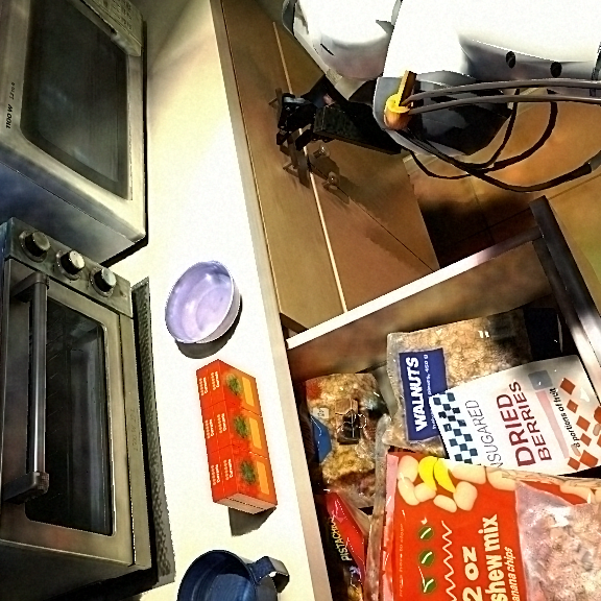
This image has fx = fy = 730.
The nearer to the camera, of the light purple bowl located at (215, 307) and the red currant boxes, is the red currant boxes.
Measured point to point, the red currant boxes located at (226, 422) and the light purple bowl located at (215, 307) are 21.9 cm apart.
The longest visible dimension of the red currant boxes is 17.3 cm.
